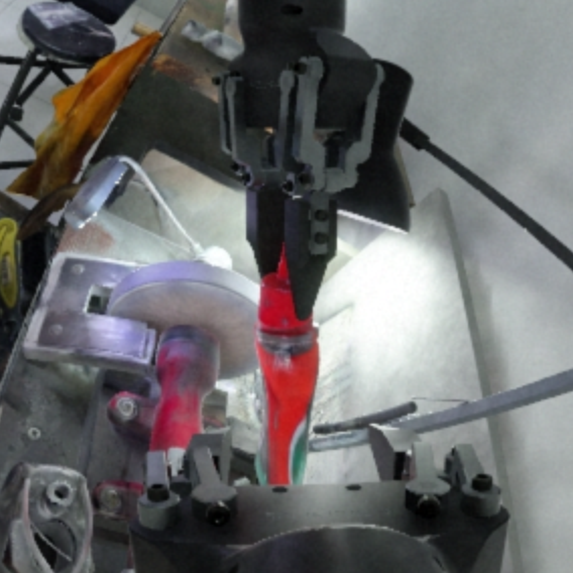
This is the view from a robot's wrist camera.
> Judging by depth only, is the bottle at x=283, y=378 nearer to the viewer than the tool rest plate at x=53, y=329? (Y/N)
Y
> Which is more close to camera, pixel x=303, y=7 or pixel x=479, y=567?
pixel x=479, y=567
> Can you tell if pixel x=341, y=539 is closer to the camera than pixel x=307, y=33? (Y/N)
Y
